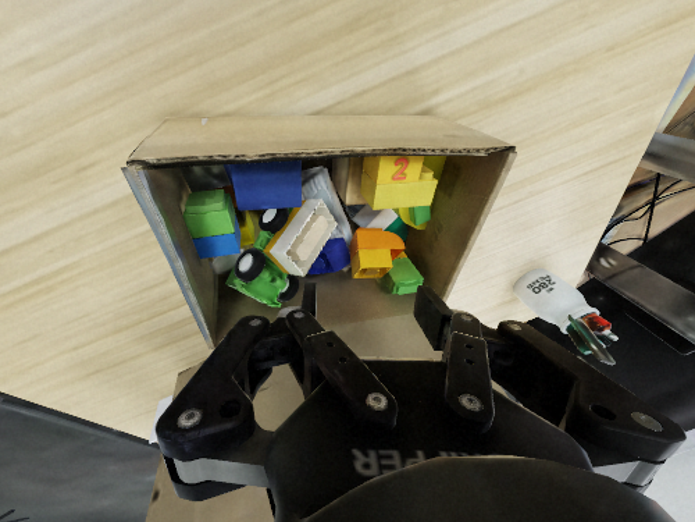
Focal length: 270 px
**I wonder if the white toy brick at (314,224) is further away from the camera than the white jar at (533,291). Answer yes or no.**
no

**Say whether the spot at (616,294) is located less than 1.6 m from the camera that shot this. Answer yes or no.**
yes

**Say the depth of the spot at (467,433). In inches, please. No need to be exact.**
Maybe 3 in.

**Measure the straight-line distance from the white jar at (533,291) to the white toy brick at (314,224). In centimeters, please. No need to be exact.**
I get 40 cm.

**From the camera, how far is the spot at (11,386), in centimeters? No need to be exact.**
Roughly 31 cm from the viewpoint.

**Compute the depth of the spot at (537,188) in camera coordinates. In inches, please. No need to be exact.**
I'd estimate 15 in.

